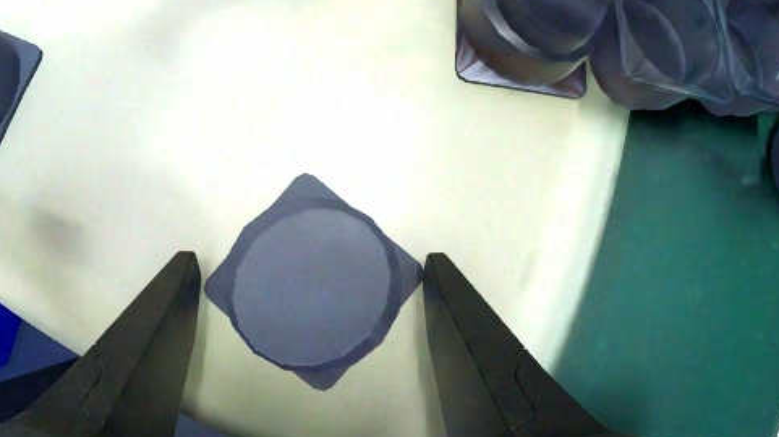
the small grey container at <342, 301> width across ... 4.0 centimeters.
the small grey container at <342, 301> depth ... 9.6 centimeters.
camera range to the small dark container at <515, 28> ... 11.8 centimeters.
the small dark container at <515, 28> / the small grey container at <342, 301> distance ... 8.1 centimeters.
